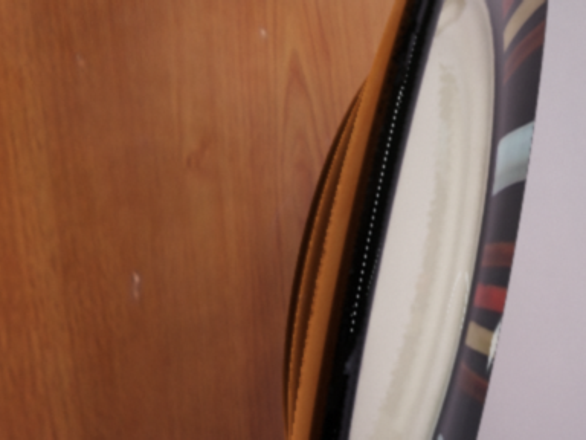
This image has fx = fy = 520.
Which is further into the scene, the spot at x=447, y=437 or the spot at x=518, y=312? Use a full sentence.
Ranking the spot at x=447, y=437 and the spot at x=518, y=312 by depth, the farther comes out as the spot at x=518, y=312.

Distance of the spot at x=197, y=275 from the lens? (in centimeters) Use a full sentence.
The range from the camera to the spot at x=197, y=275 is 20.6 cm.

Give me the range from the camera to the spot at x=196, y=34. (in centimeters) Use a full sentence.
The range from the camera to the spot at x=196, y=34 is 21.1 cm.

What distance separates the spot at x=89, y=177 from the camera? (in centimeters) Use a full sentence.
The spot at x=89, y=177 lies at roughly 17.0 cm from the camera.

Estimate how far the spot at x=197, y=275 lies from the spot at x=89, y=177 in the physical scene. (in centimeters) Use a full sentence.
Measured point to point, the spot at x=89, y=177 and the spot at x=197, y=275 are 5.8 cm apart.

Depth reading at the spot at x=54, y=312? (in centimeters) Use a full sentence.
The distance from the camera to the spot at x=54, y=312 is 15.8 cm.

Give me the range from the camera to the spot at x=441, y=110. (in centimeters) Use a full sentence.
The camera is separated from the spot at x=441, y=110 by 16.2 cm.

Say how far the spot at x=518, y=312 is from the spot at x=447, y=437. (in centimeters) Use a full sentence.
The distance from the spot at x=518, y=312 to the spot at x=447, y=437 is 21.1 cm.

